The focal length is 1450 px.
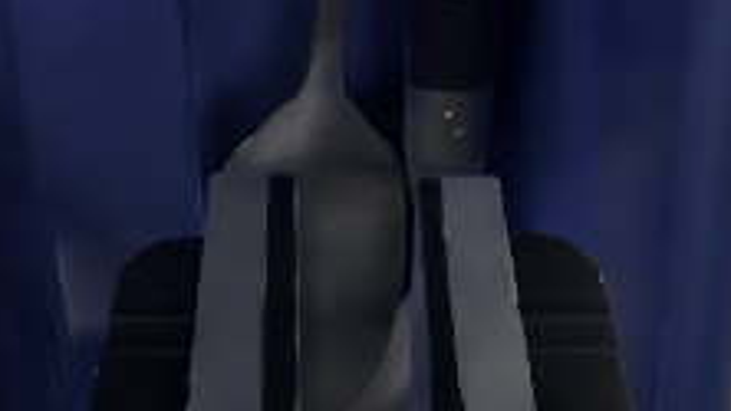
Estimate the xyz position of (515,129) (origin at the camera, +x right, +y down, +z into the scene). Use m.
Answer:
(0.021, -0.011, 0.204)

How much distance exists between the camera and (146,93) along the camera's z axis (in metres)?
0.19

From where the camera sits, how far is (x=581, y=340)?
10.3 centimetres

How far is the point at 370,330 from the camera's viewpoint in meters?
0.21

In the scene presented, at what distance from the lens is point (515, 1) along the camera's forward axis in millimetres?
194

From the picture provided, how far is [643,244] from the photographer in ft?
0.56

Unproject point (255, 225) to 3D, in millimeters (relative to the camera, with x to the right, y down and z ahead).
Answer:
(-8, 1, 108)

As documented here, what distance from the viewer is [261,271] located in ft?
0.34

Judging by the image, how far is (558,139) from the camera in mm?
193

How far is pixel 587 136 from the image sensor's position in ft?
0.60

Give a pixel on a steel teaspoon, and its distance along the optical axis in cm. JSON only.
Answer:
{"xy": [357, 307], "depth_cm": 20.6}
